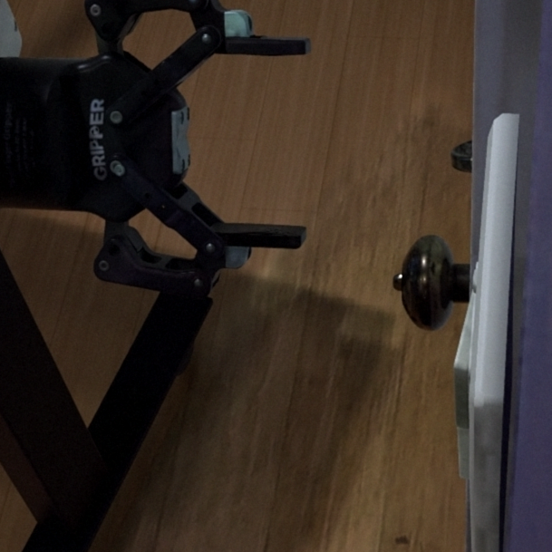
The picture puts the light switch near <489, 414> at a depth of twenty-eight centimetres.
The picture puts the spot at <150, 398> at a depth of one hundred sixty-three centimetres.
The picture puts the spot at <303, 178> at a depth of one hundred ninety-three centimetres.
